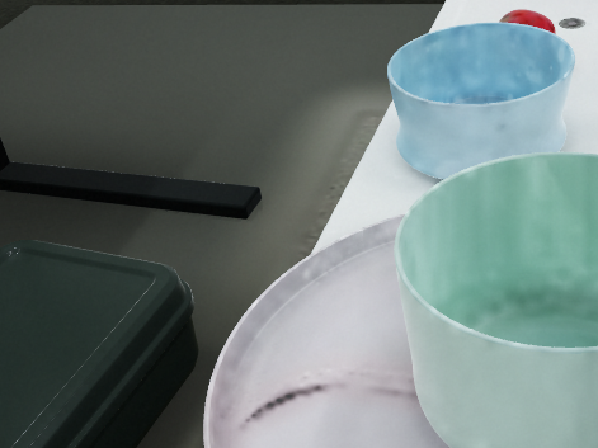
Prompt: Range to pixel 442,434?
Response: Around 369 mm

Prompt: Say which is more distant from the camera: pixel 319,62 or the blue bowl at 503,69.
Response: Pixel 319,62

Prompt: Report the depth value at pixel 389,416.
Response: Around 404 mm

Prompt: Estimate the distance between the camera and pixel 106,420.
Response: Around 1094 mm

Prompt: How far is pixel 471,326 to the blue bowl at 503,69?
Response: Around 236 mm

